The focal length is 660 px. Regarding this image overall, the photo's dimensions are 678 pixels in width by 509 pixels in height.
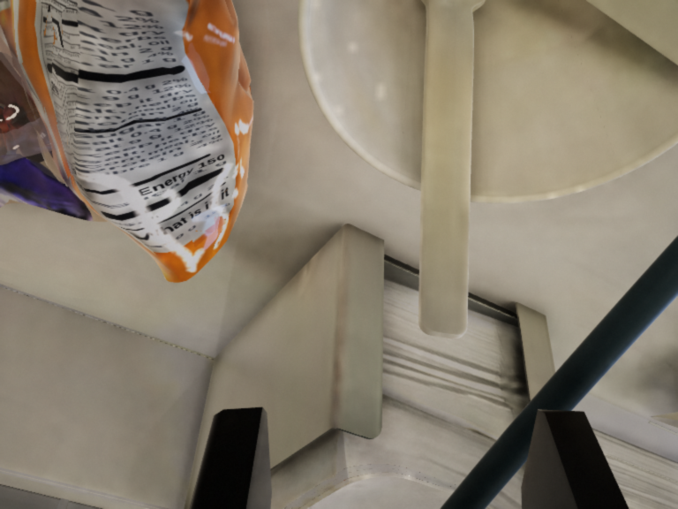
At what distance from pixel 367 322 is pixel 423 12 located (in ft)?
0.495

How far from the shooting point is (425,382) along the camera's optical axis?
0.319 meters

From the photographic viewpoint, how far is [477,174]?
16.2cm

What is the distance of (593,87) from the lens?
165 mm

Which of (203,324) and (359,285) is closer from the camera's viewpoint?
(359,285)

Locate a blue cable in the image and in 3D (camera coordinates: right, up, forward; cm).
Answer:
(647, 307), at (6.7, -1.2, 14.4)

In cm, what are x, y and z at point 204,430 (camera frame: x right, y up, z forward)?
(-8.1, -10.6, 39.8)

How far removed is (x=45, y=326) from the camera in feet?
1.285

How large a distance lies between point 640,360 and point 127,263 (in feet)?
1.042

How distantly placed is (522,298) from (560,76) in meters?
0.219

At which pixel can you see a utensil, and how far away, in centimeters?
(444,270), 14.1 centimeters

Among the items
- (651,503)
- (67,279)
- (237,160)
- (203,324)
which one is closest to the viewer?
(237,160)

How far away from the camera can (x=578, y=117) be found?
16.4 centimetres

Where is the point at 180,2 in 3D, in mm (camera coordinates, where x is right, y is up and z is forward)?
(-43, 69, 180)

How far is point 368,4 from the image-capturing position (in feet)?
0.568

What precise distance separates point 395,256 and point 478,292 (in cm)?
5.6

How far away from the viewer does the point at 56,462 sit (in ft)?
1.163

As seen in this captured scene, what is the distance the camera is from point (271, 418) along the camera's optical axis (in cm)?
31.9

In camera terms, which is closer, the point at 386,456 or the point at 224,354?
the point at 386,456
